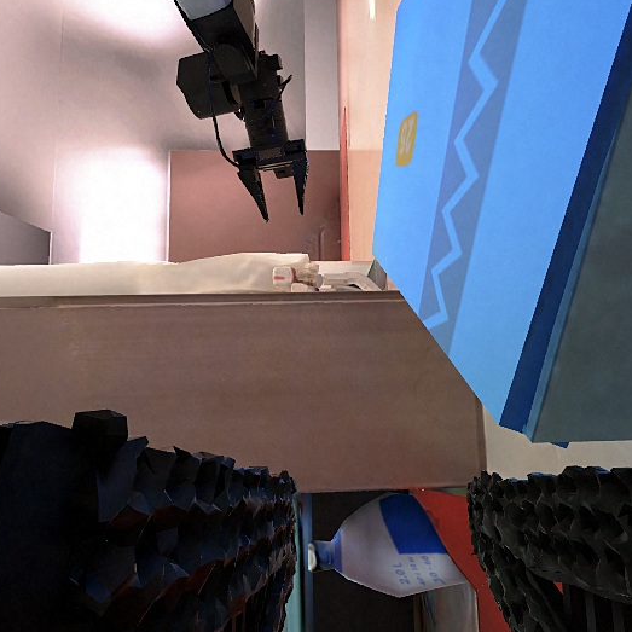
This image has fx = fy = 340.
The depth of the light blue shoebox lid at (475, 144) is 135mm.
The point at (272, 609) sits 54mm from the camera.
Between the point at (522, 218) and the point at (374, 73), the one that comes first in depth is the point at (522, 218).
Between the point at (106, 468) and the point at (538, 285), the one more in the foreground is the point at (106, 468).
